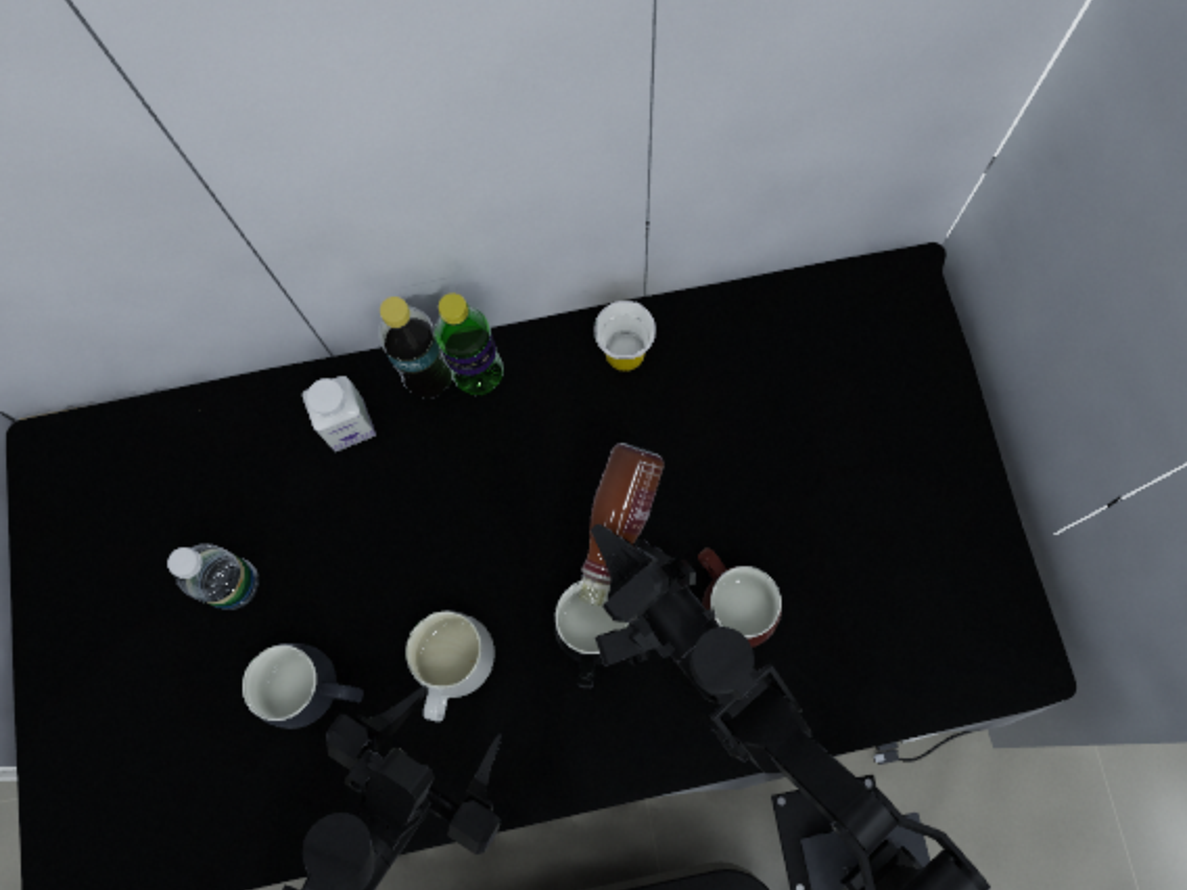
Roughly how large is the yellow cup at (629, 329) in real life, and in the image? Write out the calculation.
Actual size ≈ 7.6 cm
Endpoints: (593, 329), (655, 329)
Size in the image = 655 − 593 = 62 px
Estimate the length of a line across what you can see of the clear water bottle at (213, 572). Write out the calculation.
Actual size ≈ 6.1 cm
Endpoints: (199, 601), (225, 549)
Size in the image = √((225 − 199)² + (601 − 549)²) = 58 px
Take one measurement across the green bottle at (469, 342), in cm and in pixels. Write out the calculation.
Actual size ≈ 6.1 cm
Endpoints: (443, 355), (491, 332)
Size in the image = √((491 − 443)² + (355 − 332)²) = 53 px
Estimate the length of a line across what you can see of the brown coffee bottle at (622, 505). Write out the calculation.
Actual size ≈ 16.7 cm
Endpoints: (589, 603), (641, 449)
Size in the image = √((641 − 589)² + (603 − 449)²) = 163 px
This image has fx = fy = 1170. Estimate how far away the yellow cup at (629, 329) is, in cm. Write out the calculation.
Depth = focal length × actual size / size in the image = 1170 × 7.6 / 62 = 143.4 cm
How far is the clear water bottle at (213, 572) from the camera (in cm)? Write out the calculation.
Depth = focal length × actual size / size in the image = 1170 × 6.1 / 58 = 123.1 cm
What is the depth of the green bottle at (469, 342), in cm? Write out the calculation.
Depth = focal length × actual size / size in the image = 1170 × 6.1 / 53 = 134.7 cm
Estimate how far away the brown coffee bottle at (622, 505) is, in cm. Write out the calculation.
Depth = focal length × actual size / size in the image = 1170 × 16.7 / 163 = 119.9 cm
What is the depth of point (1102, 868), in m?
2.007
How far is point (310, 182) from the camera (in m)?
1.081
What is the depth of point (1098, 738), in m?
1.451
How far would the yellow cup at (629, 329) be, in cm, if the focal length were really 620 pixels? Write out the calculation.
Depth = focal length × actual size / size in the image = 620 × 7.6 / 62 = 76.0 cm
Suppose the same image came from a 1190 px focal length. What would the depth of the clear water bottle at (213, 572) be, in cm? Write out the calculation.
Depth = focal length × actual size / size in the image = 1190 × 6.1 / 58 = 125.2 cm
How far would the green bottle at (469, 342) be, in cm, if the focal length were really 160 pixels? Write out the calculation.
Depth = focal length × actual size / size in the image = 160 × 6.1 / 53 = 18.4 cm
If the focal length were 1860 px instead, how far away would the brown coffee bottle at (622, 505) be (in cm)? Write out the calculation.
Depth = focal length × actual size / size in the image = 1860 × 16.7 / 163 = 190.6 cm
